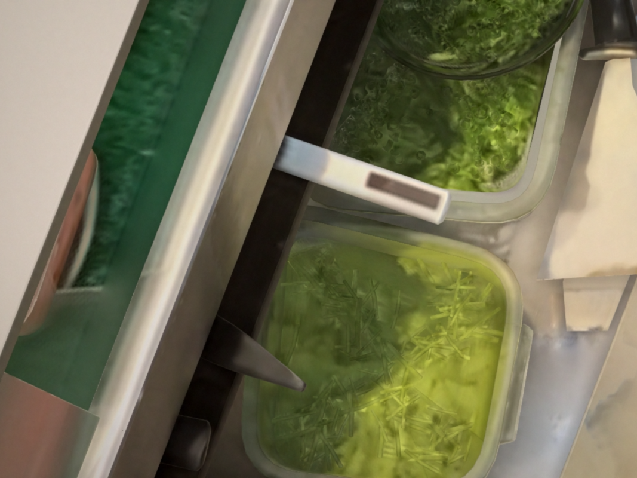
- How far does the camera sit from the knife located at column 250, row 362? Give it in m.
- About 1.55 meters from the camera.
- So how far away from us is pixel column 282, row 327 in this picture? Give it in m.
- The camera is 1.77 meters from pixel column 282, row 327.
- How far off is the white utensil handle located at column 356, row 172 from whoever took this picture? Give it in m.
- I'd say 1.56 meters.
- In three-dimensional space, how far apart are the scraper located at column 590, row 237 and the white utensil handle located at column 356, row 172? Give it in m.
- 0.26 meters
